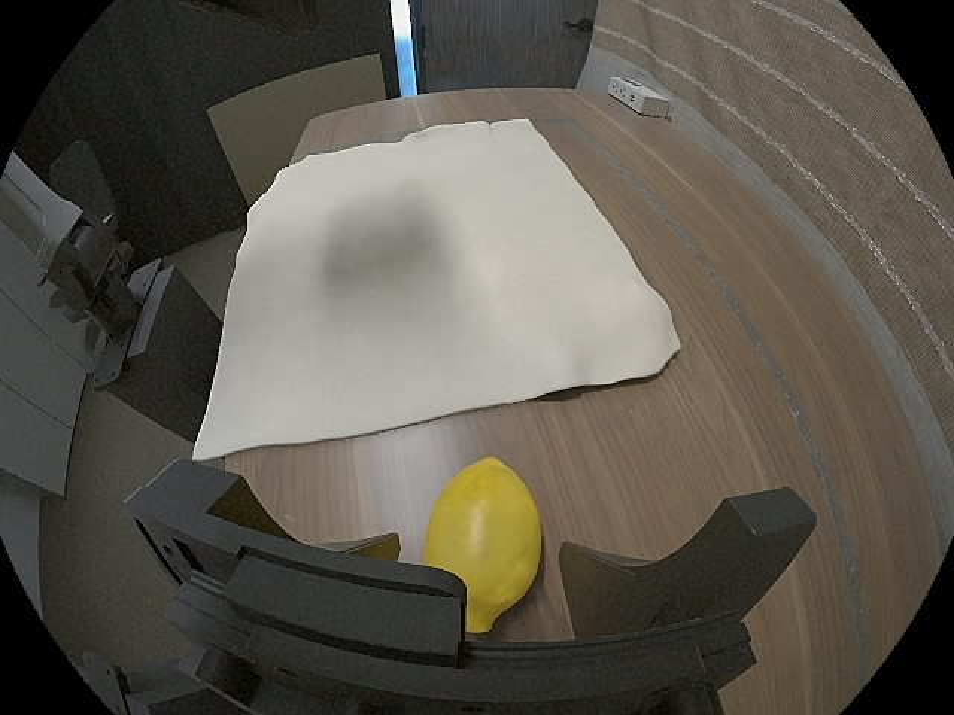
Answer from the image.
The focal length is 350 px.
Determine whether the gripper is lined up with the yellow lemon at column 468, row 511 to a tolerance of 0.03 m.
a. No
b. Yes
b.

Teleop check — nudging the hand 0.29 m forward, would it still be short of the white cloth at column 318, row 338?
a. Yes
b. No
b.

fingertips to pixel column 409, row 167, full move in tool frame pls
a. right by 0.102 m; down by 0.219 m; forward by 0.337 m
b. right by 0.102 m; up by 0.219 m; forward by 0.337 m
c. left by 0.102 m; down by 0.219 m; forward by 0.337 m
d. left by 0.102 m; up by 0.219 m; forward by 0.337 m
d.

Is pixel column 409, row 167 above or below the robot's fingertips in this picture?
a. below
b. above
b.

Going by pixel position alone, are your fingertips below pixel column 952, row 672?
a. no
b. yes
a.

